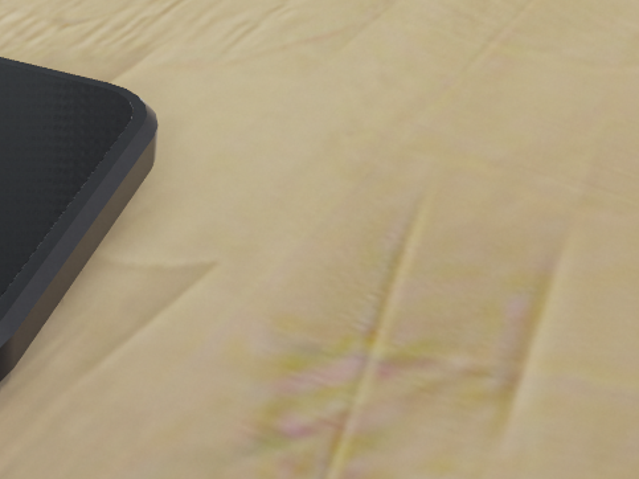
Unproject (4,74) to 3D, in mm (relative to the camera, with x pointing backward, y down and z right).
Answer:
(-331, -29, -55)

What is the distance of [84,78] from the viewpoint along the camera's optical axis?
33.3cm

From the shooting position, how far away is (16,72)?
332 mm

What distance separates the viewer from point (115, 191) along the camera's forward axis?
12.20 inches

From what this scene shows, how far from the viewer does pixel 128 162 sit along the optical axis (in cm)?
31.6

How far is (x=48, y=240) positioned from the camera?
29.4 cm

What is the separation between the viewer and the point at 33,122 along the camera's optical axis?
32.0 centimetres

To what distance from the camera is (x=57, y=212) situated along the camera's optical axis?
0.300 m

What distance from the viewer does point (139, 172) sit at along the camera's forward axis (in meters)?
0.321

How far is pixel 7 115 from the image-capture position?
321 mm

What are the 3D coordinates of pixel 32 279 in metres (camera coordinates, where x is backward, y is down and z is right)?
(-0.286, 0.006, -0.043)
